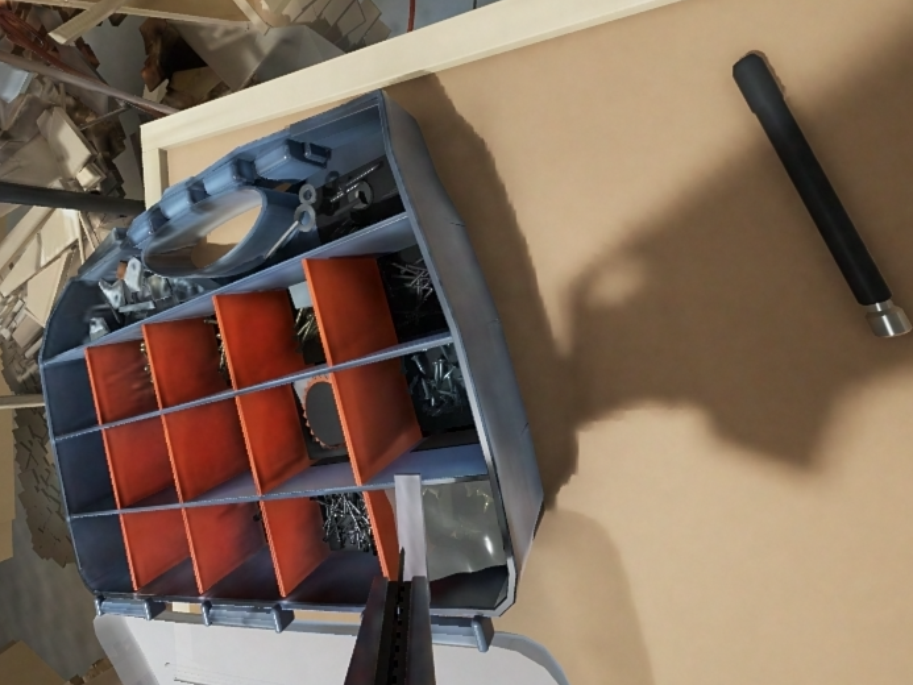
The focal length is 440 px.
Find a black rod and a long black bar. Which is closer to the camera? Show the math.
Black rod: pixel (750, 66), depth ≈ 15.1 cm
Long black bar: pixel (32, 195), depth ≈ 66.7 cm
Compare the depths: 15.1 < 66.7
Closer: black rod
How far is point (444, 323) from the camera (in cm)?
21.5
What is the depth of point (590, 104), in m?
0.184
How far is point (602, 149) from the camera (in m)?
0.182
